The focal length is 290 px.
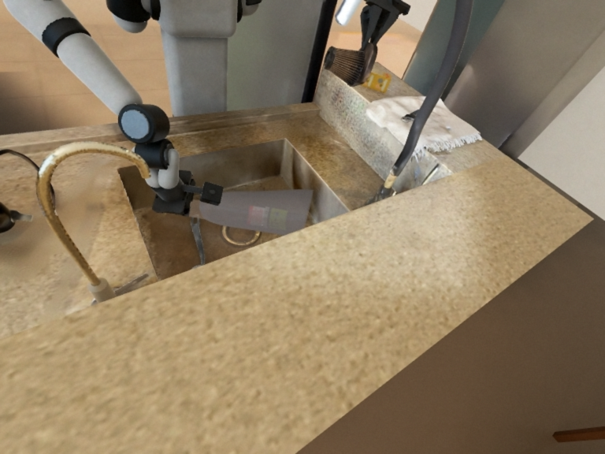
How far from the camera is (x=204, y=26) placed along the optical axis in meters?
0.747

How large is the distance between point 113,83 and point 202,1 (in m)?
0.403

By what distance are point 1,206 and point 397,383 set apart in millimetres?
1620

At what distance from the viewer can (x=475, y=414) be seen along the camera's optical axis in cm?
145.6

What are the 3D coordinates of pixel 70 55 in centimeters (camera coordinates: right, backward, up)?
(-35.7, -44.5, 26.3)

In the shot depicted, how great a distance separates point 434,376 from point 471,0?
5.420 feet

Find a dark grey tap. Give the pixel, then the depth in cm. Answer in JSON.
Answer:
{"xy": [446, 67], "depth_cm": 46.3}

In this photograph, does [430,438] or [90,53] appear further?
[430,438]

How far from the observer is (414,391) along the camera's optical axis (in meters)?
1.465

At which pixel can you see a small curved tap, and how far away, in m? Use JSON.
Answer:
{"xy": [57, 155], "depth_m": 0.248}

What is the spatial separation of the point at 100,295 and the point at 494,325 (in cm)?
211.8

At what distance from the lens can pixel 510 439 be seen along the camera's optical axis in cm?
141.6

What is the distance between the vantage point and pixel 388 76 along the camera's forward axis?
80.8cm

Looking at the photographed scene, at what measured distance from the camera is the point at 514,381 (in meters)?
1.613

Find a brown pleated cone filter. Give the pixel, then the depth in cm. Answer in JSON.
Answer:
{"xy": [361, 63], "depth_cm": 62.1}

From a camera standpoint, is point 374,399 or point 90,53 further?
point 374,399

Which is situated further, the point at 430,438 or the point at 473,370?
the point at 473,370

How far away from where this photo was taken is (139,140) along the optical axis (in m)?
0.492

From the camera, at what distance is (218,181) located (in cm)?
81.8

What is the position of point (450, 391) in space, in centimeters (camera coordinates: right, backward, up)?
(76.6, -150.2, -85.2)
